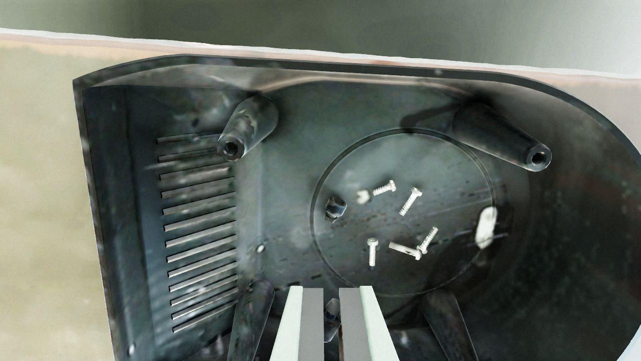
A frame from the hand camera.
I need the offset from my fingertips to the small grey stepped cylinder at x=335, y=207 along my own left/right, up/down and forward/back axes. No need to be exact.
Answer: right 0.00m, up 0.03m and forward 0.04m
